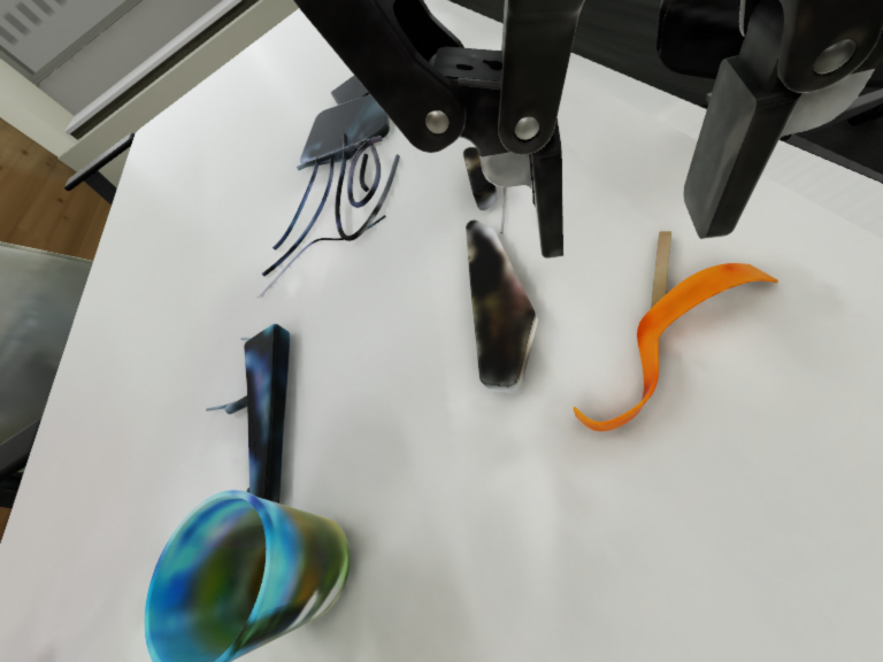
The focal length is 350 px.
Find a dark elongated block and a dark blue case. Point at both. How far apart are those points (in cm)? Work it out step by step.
Dark elongated block: at (488, 264), depth ≈ 26.6 cm
Dark blue case: at (262, 440), depth ≈ 26.7 cm
Gap across the image ≈ 21.6 cm
Depth gap = 26.7 - 26.6 = 0.1 cm
Total distance = √(gap across the image² + depth gap²) = √(21.6² + 0.1²) = 21.6 cm
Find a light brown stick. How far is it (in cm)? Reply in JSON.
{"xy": [663, 236], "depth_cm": 23.1}
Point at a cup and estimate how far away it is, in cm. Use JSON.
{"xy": [255, 595], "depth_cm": 20.8}
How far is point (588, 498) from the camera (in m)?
0.18
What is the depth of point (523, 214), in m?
0.29
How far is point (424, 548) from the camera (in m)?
0.20
